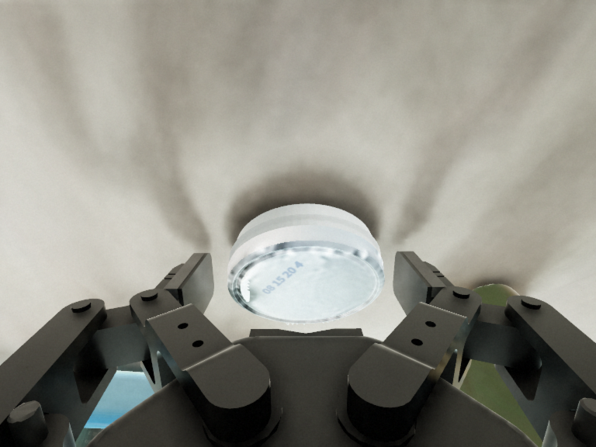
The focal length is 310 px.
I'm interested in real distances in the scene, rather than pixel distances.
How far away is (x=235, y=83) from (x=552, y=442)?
0.382 feet

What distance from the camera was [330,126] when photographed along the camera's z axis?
0.348 feet

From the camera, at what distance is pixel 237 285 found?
5.32 inches

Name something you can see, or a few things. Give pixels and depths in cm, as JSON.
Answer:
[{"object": "round lid jar", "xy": [289, 216], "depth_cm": 12.2}]

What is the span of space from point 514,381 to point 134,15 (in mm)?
147

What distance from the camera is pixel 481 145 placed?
0.112 metres

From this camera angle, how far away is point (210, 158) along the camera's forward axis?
115mm

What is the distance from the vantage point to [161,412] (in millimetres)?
61

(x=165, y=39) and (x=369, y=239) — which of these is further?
(x=369, y=239)

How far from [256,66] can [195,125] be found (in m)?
0.029

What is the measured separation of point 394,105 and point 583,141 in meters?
0.071

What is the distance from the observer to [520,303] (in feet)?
0.315

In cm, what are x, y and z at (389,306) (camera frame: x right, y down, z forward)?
(5.7, 5.1, 19.6)

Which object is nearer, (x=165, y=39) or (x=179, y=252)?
(x=165, y=39)

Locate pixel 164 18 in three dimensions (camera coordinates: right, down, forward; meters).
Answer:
(-0.035, -0.054, 0.083)

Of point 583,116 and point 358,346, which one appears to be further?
point 583,116

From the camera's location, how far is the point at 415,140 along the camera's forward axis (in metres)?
0.110

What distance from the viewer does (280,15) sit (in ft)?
0.272
